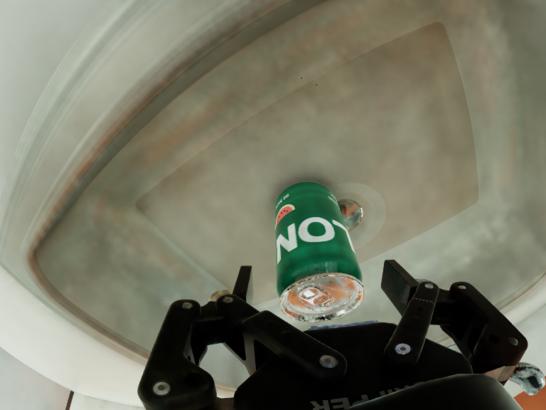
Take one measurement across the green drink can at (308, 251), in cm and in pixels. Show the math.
Physical size ≈ 5.1 cm
Edge pixels: (276, 258), (351, 244)
Size in pixels = sqrt((351 - 276)^2 + (258 - 244)^2) = 76 px
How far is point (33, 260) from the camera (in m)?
0.125
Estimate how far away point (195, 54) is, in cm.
6.3
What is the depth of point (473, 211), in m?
0.241
